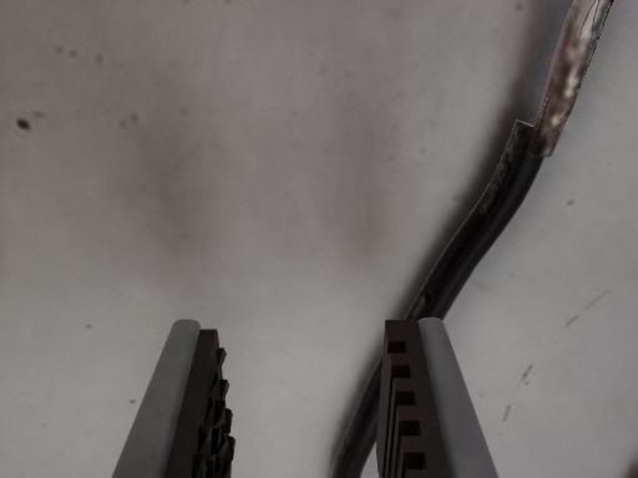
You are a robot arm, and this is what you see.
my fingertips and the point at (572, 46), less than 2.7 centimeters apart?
No
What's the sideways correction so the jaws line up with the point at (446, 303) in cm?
2.1 centimeters to the right
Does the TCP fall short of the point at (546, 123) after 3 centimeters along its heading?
No
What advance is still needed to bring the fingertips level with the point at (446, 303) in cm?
1.8 centimeters
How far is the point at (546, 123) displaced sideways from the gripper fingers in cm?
3.0 centimeters to the right
